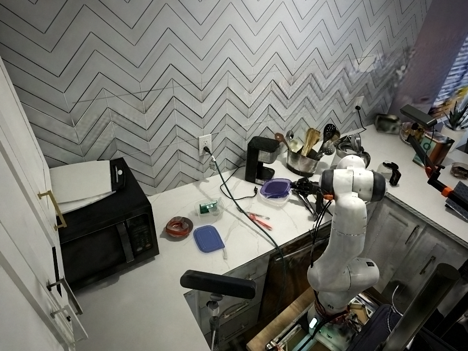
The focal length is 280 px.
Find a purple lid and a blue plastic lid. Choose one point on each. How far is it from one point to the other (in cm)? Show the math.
Purple lid: pixel (284, 186), depth ~ 157.4 cm
Blue plastic lid: pixel (205, 241), depth ~ 134.6 cm
Offset across the image ~ 48.7 cm
Depth offset = 157.4 - 134.6 = 22.8 cm
Total distance = sqrt(offset across the image**2 + depth offset**2) = sqrt(48.7**2 + 22.8**2) = 53.8 cm
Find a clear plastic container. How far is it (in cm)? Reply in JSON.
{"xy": [284, 200], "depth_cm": 161.6}
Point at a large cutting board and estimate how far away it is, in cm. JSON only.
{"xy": [80, 204], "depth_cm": 103.7}
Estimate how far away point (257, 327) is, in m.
1.937
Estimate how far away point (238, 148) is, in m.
1.762
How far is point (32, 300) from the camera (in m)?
0.470
